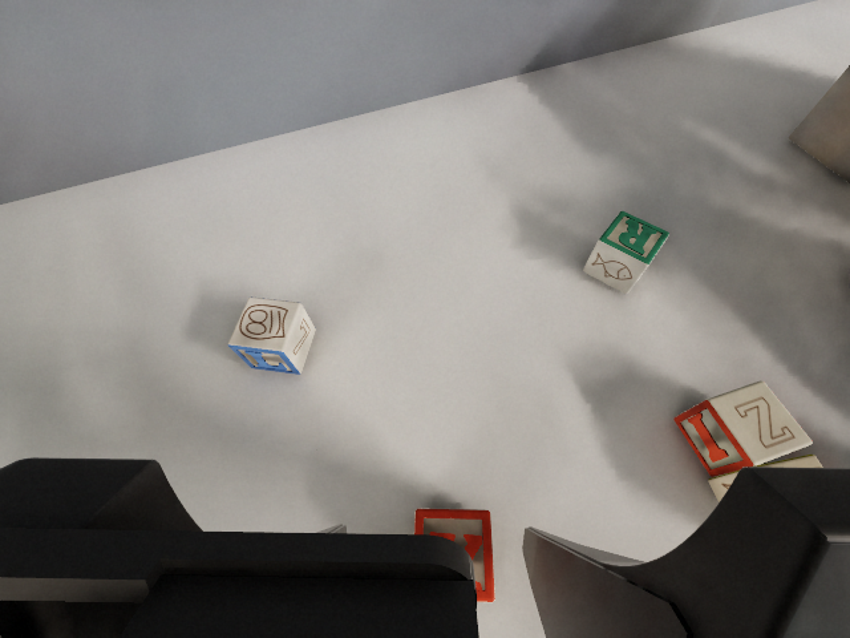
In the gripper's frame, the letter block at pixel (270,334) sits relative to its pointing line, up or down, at 5cm up.
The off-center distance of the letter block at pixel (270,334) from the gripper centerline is 8cm to the left.
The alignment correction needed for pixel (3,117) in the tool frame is 28cm to the left and 16cm up.
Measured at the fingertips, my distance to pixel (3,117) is 37cm.
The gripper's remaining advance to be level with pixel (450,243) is 16cm.
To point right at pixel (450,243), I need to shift 1cm to the right and 8cm up.
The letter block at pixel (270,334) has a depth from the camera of 20cm.
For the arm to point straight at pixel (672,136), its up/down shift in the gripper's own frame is 15cm up.
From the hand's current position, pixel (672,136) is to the right.
